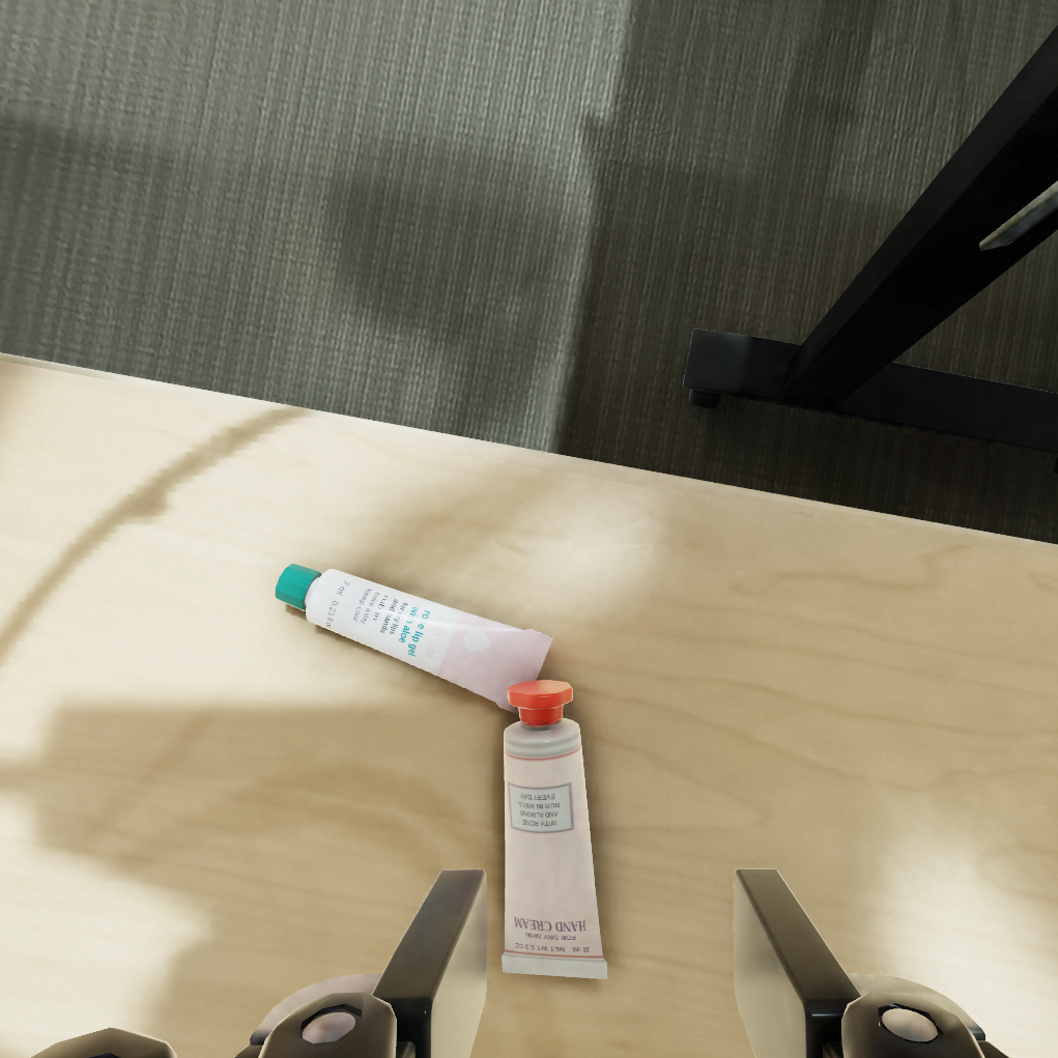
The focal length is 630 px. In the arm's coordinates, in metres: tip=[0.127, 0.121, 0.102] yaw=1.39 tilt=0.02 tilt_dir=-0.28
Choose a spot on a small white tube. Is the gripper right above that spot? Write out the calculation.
Small white tube: at (464, 658)
Where the gripper would land: (605, 794)
Error right in the picture ≈ -0.039 m
Error up in the picture ≈ 0.039 m
Picture right, in the arm's axes = (cos(yaw), sin(yaw)) = (cos(1.39), sin(1.39)) = (0.180, 0.984)
Picture up, in the arm's axes = (-sin(yaw), cos(yaw)) = (-0.984, 0.180)
Move = error right · picture right + error up · picture up = -0.039 · (0.180, 0.984) + 0.039 · (-0.984, 0.180) = (-0.045, -0.031) m
New position = tip + move = (0.127, 0.121) + (-0.045, -0.031) = (0.082, 0.090) m
Length of the move = √((-0.045)² + (-0.031)²) = 0.055 m
Lined up (within 0.02 m)? 0.055 ≥ 0.02, so no
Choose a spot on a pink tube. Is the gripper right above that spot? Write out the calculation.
Pink tube: at (558, 947)
Where the gripper would land: (605, 794)
Error right in the picture ≈ -0.013 m
Error up in the picture ≈ -0.039 m
Picture right, in the arm's axes = (cos(yaw), sin(yaw)) = (cos(1.39), sin(1.39)) = (0.180, 0.984)
Picture up, in the arm's axes = (-sin(yaw), cos(yaw)) = (-0.984, 0.180)
Move = error right · picture right + error up · picture up = -0.013 · (0.180, 0.984) + (-0.039) · (-0.984, 0.180) = (0.036, -0.020) m
New position = tip + move = (0.127, 0.121) + (0.036, -0.020) = (0.163, 0.101) m
Length of the move = √(0.036² + (-0.020)²) = 0.041 m
Lined up (within 0.02 m)? 0.041 ≥ 0.02, so no
